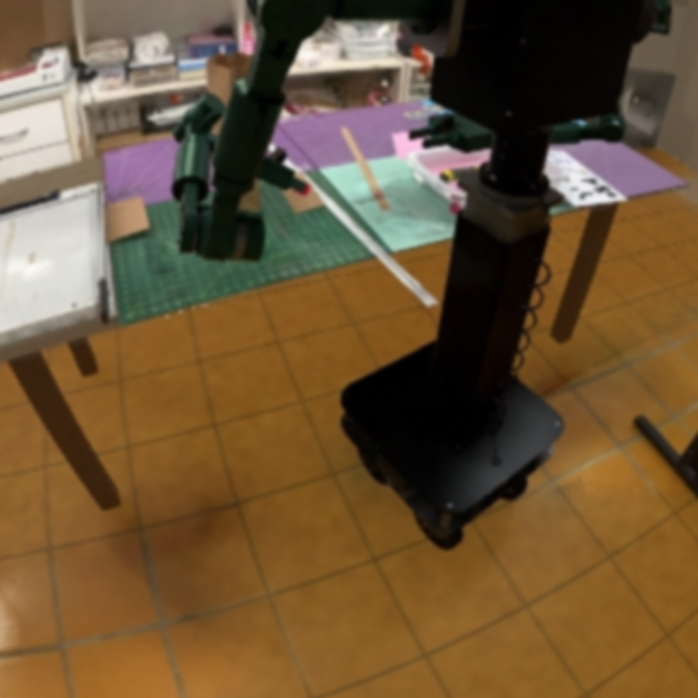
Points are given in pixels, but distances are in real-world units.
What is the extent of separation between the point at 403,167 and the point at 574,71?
82.2 cm

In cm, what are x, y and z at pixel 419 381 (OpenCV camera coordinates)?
(19.3, 9.2, 146.2)

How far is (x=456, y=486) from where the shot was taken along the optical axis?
122.2 centimetres

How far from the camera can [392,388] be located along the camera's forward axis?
4.740 ft

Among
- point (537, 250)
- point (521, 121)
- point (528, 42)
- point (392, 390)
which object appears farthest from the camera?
point (392, 390)

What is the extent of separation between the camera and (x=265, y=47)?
1.654 feet

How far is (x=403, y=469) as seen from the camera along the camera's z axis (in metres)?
1.26

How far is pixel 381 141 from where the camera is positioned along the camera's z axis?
160.2 centimetres

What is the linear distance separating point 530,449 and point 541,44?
0.99 m

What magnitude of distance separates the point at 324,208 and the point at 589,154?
1017 mm

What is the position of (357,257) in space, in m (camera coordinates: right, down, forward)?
(0.018, -0.199, 1.141)

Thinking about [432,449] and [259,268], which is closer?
[259,268]

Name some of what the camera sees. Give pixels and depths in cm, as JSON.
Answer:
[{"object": "purple cutting mat", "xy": [611, 160], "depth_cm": 160.4}, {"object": "white paper guillotine", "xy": [18, 274], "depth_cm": 101.8}, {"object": "mint green cutting mat", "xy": [416, 217], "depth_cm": 126.4}]

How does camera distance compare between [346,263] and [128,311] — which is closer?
[128,311]

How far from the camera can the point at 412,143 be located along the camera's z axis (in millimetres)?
1590

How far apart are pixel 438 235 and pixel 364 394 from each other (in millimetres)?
477

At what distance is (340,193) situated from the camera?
1.34 metres

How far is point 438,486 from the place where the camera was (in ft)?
4.01
